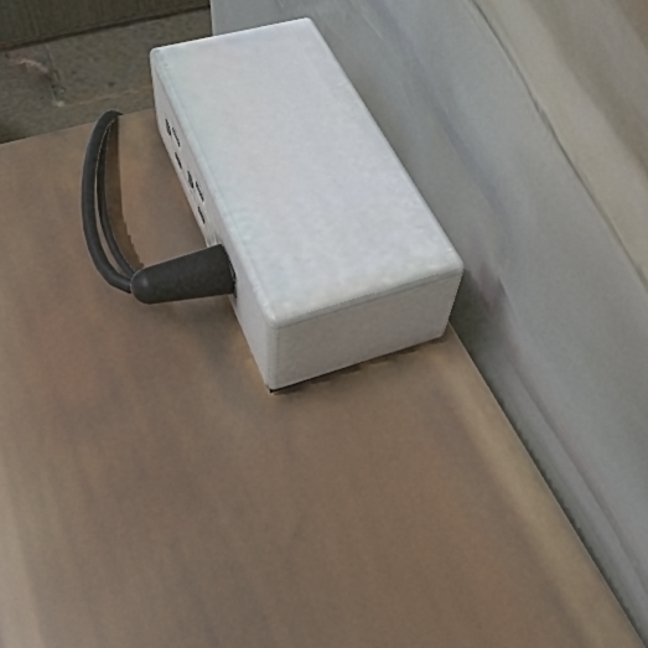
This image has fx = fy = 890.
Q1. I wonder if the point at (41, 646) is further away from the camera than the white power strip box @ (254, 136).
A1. no

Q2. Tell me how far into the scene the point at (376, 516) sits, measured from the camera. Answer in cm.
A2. Roughly 29.3 cm.

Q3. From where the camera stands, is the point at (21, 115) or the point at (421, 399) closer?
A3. Closer: the point at (421, 399)

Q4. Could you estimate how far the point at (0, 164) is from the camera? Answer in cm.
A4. Looks like 37.1 cm.

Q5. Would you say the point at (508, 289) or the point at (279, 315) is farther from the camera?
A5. It's the point at (508, 289).

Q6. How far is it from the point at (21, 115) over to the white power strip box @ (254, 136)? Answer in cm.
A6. Looks like 142.1 cm.

